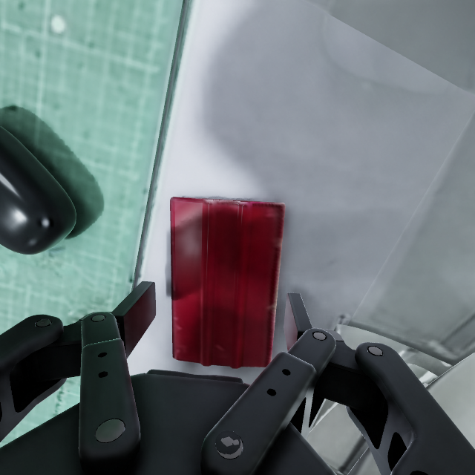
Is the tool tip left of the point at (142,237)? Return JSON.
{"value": false}
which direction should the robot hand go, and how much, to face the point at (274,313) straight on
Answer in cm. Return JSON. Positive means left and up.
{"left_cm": -3.1, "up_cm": -1.3}
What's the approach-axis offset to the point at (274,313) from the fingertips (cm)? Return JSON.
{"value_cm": 0.5}
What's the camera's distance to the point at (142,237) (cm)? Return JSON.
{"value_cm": 16.2}
